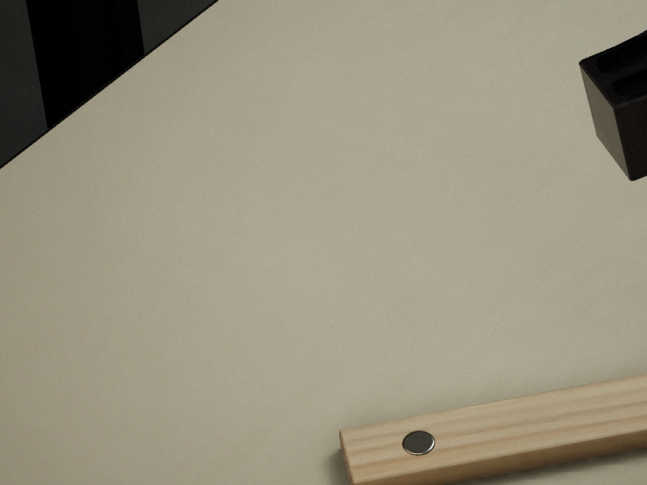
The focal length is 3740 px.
(1) The wooden stick at (522, 447) closer than 100 cm to the lens? Write 1 for yes and 0 for no.
Solution: 1
(2) Let me know the depth of the surface at (290, 427).
Solution: 85.8 cm
(3) How far does the camera sit from the surface at (338, 320)?
Solution: 88.1 cm
(4) Which is the far one, the surface at (500, 416) or the surface at (134, 23)?
Solution: the surface at (134, 23)
(5) the camera and the surface at (581, 51) more than 40 cm apart? Write 1 for yes and 0 for no.
Solution: 1
(6) Find the depth of the surface at (23, 222).
Solution: 91.1 cm
(7) Estimate depth: the surface at (377, 195).
Solution: 90.9 cm
